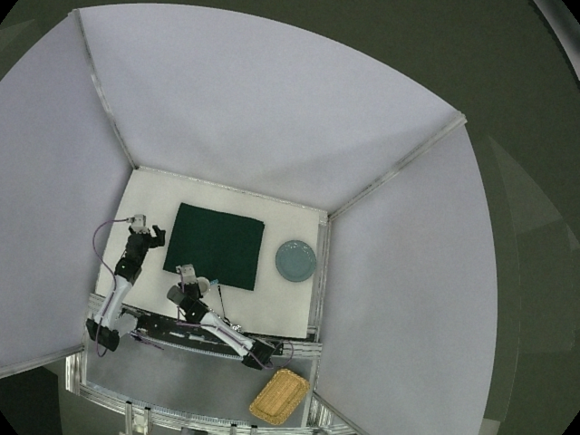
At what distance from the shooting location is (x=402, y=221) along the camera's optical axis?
79.8 cm

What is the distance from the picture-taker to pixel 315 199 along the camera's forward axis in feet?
4.259

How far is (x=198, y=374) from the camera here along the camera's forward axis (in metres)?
0.913

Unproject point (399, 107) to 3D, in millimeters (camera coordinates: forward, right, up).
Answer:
(618, 328, 331)

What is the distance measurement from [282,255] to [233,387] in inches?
28.67

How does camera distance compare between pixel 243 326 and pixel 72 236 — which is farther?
pixel 243 326

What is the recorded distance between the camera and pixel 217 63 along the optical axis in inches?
22.07

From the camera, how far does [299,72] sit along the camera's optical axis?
1.869ft

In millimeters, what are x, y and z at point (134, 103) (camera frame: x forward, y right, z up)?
(712, -594, 435)

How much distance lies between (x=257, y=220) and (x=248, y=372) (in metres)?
0.781

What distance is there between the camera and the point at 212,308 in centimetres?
104.5

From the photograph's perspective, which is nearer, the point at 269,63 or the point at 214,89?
the point at 269,63

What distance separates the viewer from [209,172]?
117.1 cm

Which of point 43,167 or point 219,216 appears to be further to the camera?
point 219,216

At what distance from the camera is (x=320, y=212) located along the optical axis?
138.8cm

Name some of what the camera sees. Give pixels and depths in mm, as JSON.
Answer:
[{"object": "light teal plate", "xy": [294, 254], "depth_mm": 1242}, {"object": "dark green cloth", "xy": [225, 257], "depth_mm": 1136}, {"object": "wicker basket", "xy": [275, 399], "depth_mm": 964}]

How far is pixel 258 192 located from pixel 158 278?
2.302 ft

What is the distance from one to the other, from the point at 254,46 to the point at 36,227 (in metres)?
0.874
